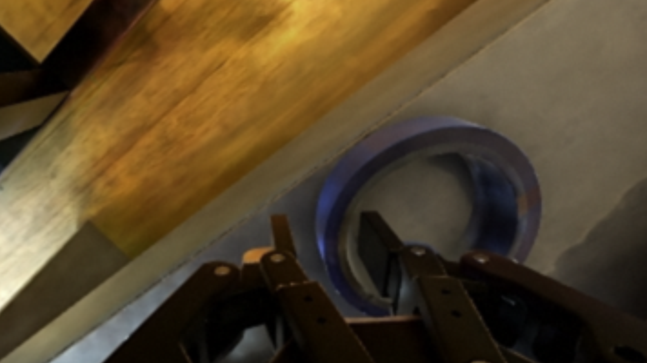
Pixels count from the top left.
How much should the claw move across and up or down to aim at the spot at 440,173? Report lengths in centimetres. No need to be exact. Leave out the unit. Count right and down as positive. Answer: (6, -2)
would 3 cm of forward travel leave the gripper short of the spot at 440,173 Answer: No.
